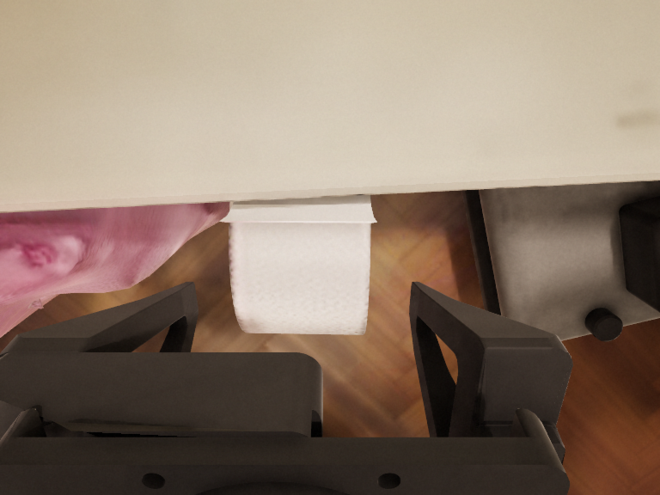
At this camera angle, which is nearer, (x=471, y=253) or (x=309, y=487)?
(x=309, y=487)

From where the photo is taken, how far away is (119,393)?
0.101m

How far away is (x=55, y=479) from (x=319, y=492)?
0.045 metres

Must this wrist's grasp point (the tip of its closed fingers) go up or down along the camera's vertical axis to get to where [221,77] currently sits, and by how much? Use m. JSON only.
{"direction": "up", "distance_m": 0.062}

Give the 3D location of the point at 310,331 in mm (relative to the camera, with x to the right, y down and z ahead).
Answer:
(-8, 33, 197)

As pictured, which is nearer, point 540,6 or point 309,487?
point 309,487

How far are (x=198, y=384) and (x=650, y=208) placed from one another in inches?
26.49

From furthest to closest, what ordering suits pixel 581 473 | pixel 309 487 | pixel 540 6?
pixel 581 473, pixel 540 6, pixel 309 487

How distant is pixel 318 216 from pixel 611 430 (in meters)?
1.083

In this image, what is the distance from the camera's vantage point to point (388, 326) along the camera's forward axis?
0.932 metres

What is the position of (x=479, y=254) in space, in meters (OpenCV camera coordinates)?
(0.233, 0.011, 0.788)

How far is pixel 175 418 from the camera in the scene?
0.308 feet

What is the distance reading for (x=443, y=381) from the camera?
162 millimetres

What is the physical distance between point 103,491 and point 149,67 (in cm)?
9.9

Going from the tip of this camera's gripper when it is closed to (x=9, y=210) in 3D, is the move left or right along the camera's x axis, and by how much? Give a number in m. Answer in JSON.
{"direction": "left", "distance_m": 0.080}

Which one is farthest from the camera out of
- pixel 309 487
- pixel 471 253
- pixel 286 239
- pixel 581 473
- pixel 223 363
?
pixel 581 473

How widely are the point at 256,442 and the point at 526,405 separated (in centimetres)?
6.5

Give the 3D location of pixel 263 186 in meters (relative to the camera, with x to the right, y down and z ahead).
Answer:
(-0.018, -0.017, 0.139)

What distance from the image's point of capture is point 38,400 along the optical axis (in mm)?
100

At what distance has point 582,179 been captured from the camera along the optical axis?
140 mm

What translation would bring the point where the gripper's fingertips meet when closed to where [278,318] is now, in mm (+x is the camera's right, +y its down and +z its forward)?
(-9, 8, -2)

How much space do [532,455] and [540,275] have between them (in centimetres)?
65.7

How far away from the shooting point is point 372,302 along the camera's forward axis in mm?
917

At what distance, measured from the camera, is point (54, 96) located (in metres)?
0.131

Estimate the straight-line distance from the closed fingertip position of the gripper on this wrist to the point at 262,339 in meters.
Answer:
0.773

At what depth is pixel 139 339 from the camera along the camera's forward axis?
0.450 feet

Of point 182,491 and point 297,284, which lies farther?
point 297,284
